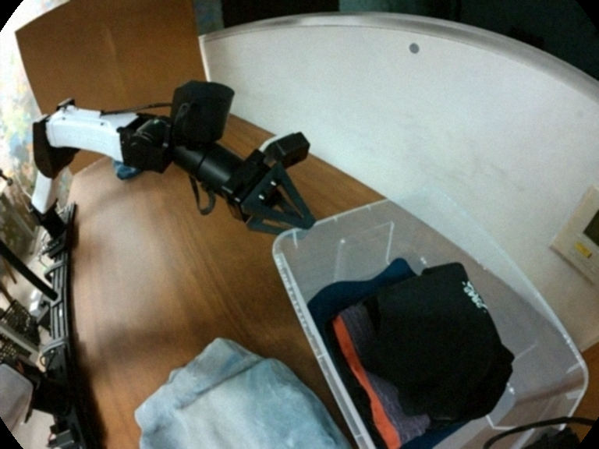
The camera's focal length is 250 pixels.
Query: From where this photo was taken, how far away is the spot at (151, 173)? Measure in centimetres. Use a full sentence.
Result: From the viewpoint of this photo, the spot at (151, 173) is 69.3 cm away.
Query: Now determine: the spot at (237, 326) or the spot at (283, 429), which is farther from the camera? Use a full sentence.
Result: Between the spot at (237, 326) and the spot at (283, 429), the greater distance from the camera belongs to the spot at (237, 326).
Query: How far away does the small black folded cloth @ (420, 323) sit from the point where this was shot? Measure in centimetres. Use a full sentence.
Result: The camera is separated from the small black folded cloth @ (420, 323) by 23.6 cm.
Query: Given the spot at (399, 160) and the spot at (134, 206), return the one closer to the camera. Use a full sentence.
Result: Of the spot at (399, 160) and the spot at (134, 206), the shallower in depth is the spot at (399, 160).
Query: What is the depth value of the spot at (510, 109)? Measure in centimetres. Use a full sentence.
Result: The z-distance from the camera to the spot at (510, 109) is 22.7 cm.
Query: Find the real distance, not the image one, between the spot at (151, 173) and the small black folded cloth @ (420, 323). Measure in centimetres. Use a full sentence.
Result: Measured in 3D, the distance from the spot at (151, 173) to the small black folded cloth @ (420, 323) is 81.8 cm.
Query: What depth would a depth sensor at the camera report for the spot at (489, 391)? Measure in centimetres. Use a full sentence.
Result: The spot at (489, 391) lies at roughly 18.5 cm from the camera.
